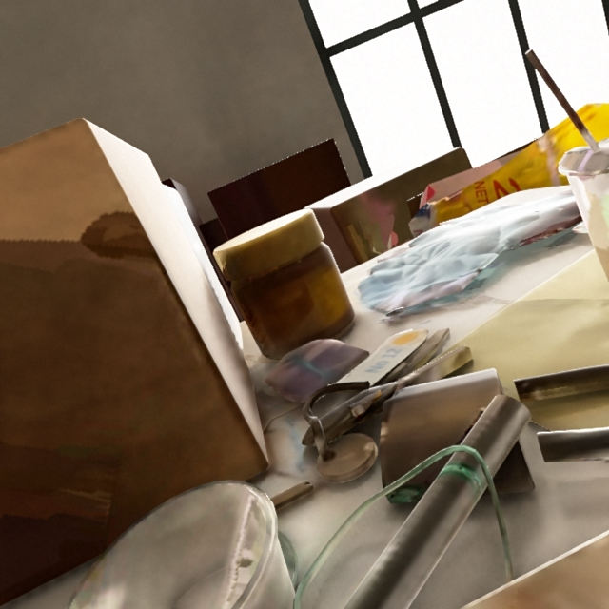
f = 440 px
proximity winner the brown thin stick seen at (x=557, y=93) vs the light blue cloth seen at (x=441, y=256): The brown thin stick
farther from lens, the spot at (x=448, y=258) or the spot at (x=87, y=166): The spot at (x=448, y=258)
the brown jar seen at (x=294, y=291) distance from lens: 271 millimetres
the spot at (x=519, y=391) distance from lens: 149 millimetres
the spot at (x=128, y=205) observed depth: 153 millimetres
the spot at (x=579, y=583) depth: 90 millimetres
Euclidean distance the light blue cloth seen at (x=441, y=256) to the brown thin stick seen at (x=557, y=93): 164 millimetres
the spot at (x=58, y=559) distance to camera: 171 millimetres
